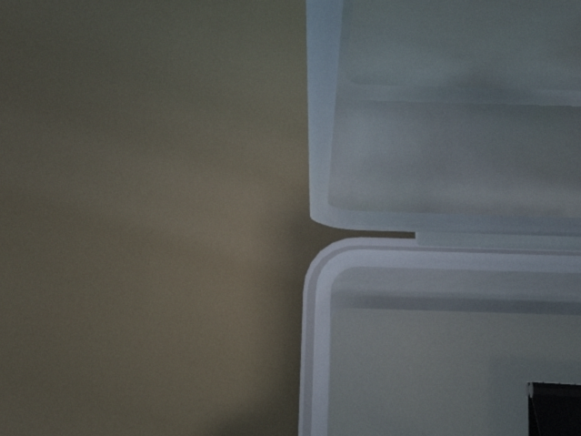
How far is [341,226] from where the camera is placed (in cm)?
9.8

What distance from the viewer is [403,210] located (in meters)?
0.100

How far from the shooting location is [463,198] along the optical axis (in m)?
0.100

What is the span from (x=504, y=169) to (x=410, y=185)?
0.50 inches

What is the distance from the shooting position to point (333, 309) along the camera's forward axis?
0.140m

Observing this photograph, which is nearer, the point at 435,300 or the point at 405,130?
the point at 405,130

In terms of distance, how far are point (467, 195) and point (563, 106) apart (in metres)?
0.018

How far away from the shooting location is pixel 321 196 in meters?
0.082

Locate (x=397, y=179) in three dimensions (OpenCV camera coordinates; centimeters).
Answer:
(1.4, -0.5, 10.1)

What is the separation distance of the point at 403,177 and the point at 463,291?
0.043 metres

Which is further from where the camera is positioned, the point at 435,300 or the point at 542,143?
the point at 435,300

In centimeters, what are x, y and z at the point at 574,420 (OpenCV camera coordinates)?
(4.8, 3.4, 12.7)

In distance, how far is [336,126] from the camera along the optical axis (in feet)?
0.331

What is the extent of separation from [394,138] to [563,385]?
0.193 ft

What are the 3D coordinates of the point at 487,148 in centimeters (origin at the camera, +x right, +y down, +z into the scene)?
(2.7, -0.9, 10.1)

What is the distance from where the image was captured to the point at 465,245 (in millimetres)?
101

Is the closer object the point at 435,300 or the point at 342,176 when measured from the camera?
the point at 342,176

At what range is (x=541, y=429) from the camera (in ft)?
0.410

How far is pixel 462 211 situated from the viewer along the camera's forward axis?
100 millimetres
